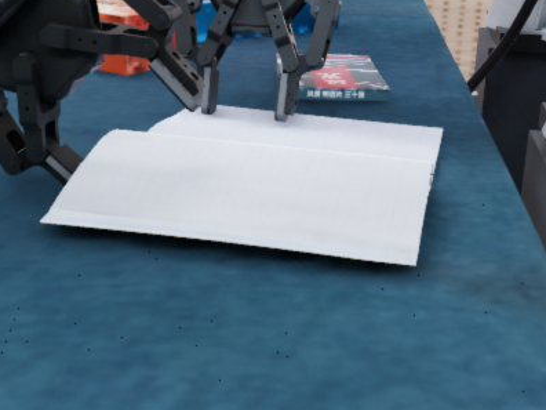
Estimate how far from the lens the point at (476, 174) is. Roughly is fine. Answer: I'd estimate 68 cm.
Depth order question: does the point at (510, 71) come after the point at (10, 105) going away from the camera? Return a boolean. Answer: True
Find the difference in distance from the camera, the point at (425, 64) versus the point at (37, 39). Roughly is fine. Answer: 45 cm.
